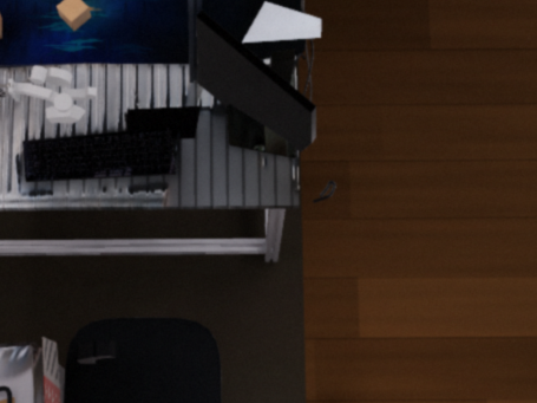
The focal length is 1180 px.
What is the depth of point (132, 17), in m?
3.101
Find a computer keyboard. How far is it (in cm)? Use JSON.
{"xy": [138, 157], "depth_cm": 298.5}
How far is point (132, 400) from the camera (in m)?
3.119
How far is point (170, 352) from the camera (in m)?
3.150
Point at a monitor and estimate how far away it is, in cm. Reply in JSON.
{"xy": [276, 114], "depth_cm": 281.1}
